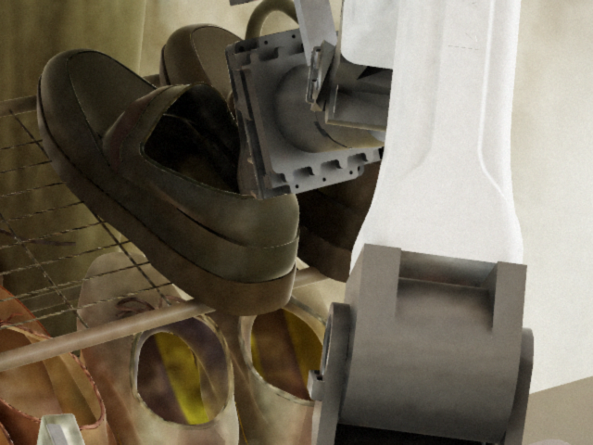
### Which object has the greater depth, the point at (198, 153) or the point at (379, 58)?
point at (198, 153)

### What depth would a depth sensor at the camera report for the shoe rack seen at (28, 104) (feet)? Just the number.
5.2

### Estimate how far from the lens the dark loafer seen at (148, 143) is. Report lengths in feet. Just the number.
5.0

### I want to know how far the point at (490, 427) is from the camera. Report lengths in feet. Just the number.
2.6

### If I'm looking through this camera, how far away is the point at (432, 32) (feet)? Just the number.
2.7

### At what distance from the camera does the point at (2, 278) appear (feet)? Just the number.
6.3

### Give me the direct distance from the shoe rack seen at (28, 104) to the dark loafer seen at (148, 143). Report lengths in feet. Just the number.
0.4

